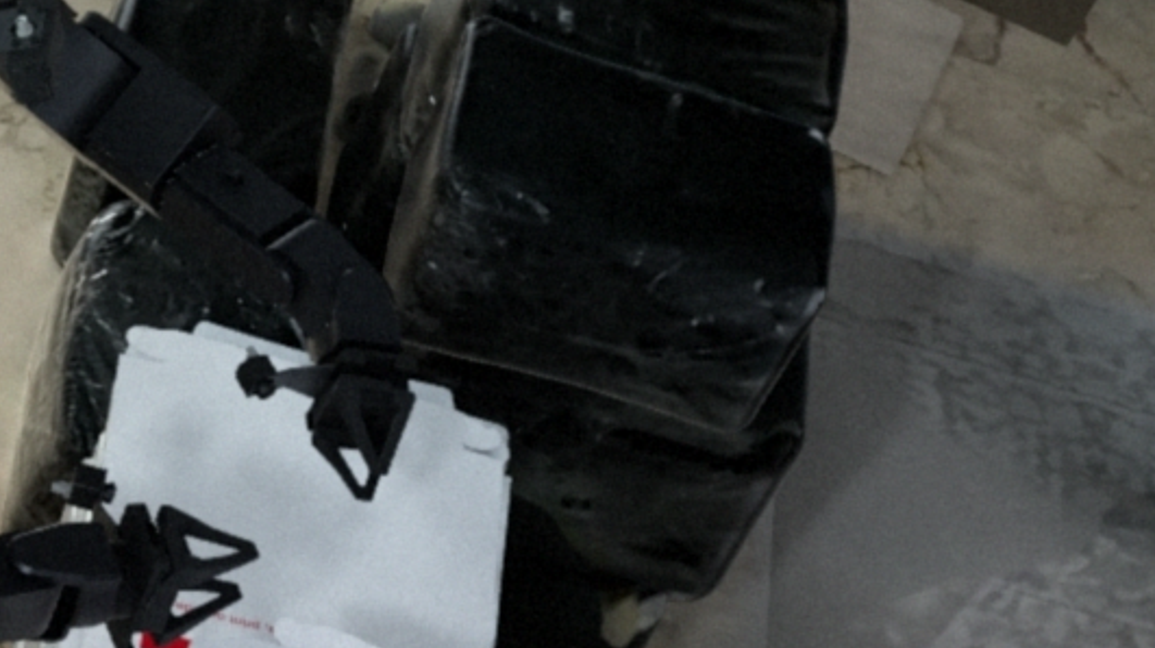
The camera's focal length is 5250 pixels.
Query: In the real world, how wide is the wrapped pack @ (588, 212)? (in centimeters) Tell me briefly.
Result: roughly 30 cm
